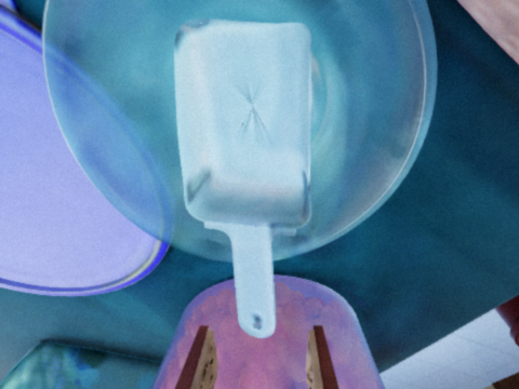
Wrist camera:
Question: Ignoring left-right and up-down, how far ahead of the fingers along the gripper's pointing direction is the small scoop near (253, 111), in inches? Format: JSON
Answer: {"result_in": 1.9}

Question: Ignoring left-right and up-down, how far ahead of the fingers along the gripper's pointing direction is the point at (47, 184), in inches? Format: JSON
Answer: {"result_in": 2.8}

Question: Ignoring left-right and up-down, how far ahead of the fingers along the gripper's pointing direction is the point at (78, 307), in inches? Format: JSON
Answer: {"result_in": 3.9}

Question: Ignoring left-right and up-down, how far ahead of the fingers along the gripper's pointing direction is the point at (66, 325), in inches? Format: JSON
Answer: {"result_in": 4.1}

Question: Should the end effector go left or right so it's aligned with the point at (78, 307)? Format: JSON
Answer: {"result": "left"}

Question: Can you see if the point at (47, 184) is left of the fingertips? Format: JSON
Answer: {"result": true}

